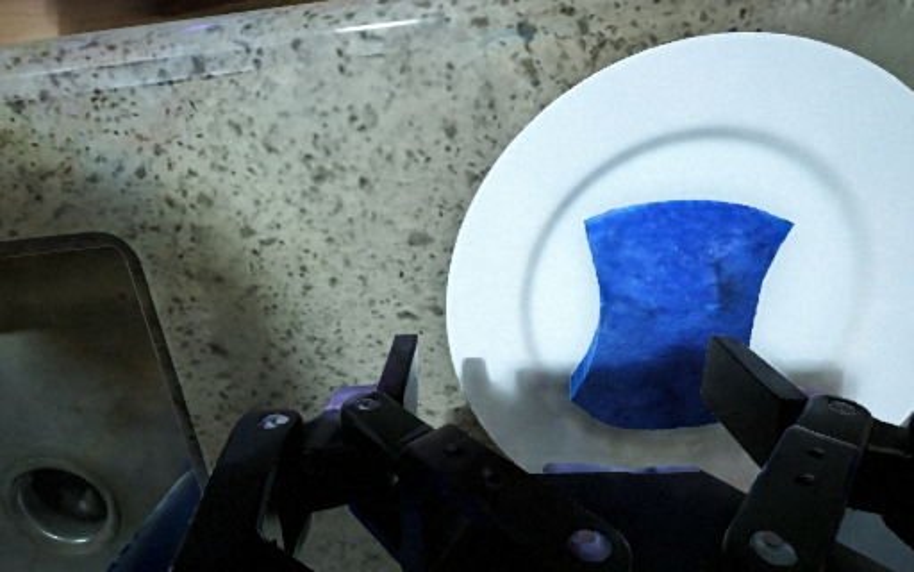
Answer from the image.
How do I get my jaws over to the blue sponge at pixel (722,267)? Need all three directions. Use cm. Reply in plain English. Estimate: 7.7 cm right, 1.1 cm up and 5.1 cm forward.
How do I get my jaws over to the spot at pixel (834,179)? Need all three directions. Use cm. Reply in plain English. Estimate: 12.4 cm right, 4.5 cm up and 6.5 cm forward.
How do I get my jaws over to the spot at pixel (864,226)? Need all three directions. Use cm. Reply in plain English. Estimate: 14.1 cm right, 2.6 cm up and 6.4 cm forward.
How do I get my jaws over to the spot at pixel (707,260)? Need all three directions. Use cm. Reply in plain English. Estimate: 7.1 cm right, 1.4 cm up and 5.1 cm forward.
